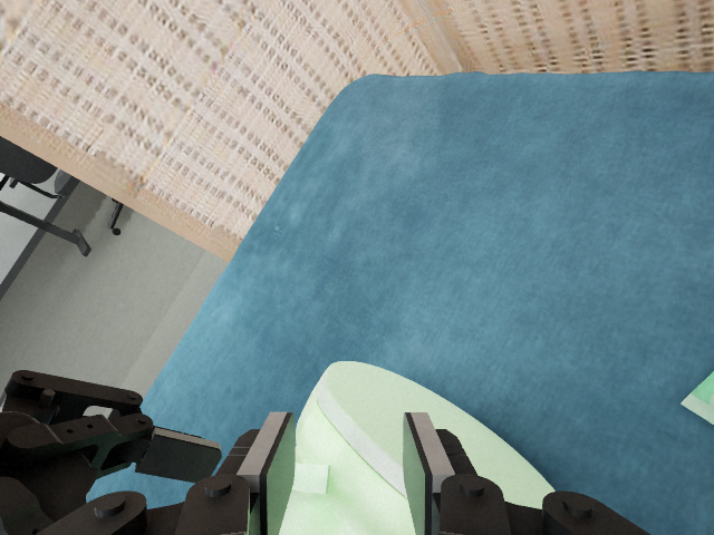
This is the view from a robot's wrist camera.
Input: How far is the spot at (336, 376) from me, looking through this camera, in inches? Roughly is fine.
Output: 9 inches, roughly.
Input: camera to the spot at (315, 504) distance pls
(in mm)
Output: It's about 194 millimeters away.
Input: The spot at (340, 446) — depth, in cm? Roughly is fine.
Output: Its depth is about 19 centimeters.
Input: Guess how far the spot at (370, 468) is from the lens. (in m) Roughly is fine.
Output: I'd estimate 0.18 meters.
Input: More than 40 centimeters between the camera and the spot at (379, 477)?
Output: no
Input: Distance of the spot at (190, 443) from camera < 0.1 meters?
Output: no
